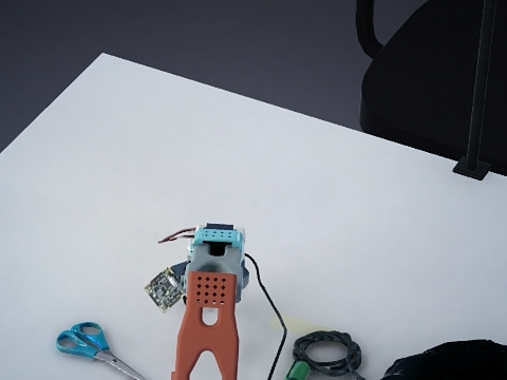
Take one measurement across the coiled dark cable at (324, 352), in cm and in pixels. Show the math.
True size: about 7.8 cm
Opposite edges: (292, 348), (362, 357)
Size in pixels = sqrt((362 - 292)^2 + (357 - 348)^2) = 71 px
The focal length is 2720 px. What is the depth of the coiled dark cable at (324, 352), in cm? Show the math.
Depth = focal length * true size / size in pixels = 2720 * 7.8 / 71 = 298.8 cm
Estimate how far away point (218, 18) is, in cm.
502.7
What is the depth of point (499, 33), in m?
4.131
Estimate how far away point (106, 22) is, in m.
4.994
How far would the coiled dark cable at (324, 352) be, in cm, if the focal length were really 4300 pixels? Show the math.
Depth = focal length * true size / size in pixels = 4300 * 7.8 / 71 = 472.4 cm
